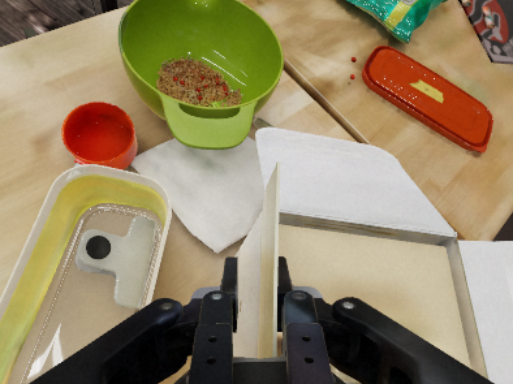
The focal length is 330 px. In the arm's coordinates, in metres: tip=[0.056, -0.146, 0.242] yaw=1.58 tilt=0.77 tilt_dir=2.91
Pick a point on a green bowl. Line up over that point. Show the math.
Green bowl: pixel (186, 7)
Where the gripper would land: (212, 315)
Gap right in the image ≈ -0.058 m
Gap up in the image ≈ 0.371 m
Image right, in the arm's axes = (cos(yaw), sin(yaw)) = (cos(1.58), sin(1.58)) = (-0.009, 1.000)
Image up, in the arm's axes = (-sin(yaw), cos(yaw)) = (-1.000, -0.009)
Move = gap right * image right + gap up * image up = -0.058 * (-0.009, 1.000) + 0.371 * (-1.000, -0.009) = (-0.370, -0.061) m
New position = tip + move = (0.056, -0.146) + (-0.370, -0.061) = (-0.314, -0.207) m
Distance to move = sqrt((-0.370)^2 + (-0.061)^2) = 0.375 m
Lined up before moving (within 0.02 m)? 0.375 >= 0.02, so no
